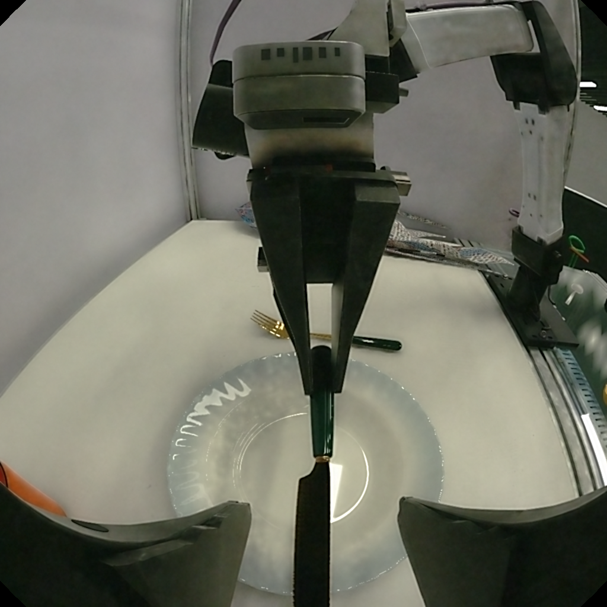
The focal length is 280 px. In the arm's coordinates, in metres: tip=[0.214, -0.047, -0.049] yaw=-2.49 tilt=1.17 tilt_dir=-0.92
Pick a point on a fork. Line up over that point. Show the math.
Fork: pixel (363, 339)
Going straight down, the gripper lands at: (321, 513)
Offset right in the image ≈ 0.064 m
Offset up in the image ≈ 0.214 m
Image right, in the arm's axes = (cos(yaw), sin(yaw)) = (cos(-2.49), sin(-2.49)) = (-0.795, -0.606)
Image up, in the arm's axes = (-sin(yaw), cos(yaw)) = (0.606, -0.795)
Move = offset right × image right + offset up × image up = 0.064 × (-0.795, -0.606) + 0.214 × (0.606, -0.795) = (0.079, -0.209) m
Target = tip + move = (0.214, -0.047) + (0.079, -0.209) = (0.293, -0.256) m
Length of the move = √(0.079² + (-0.209)²) = 0.223 m
Already lined up (within 0.02 m)? 0.223 ≥ 0.02, so no
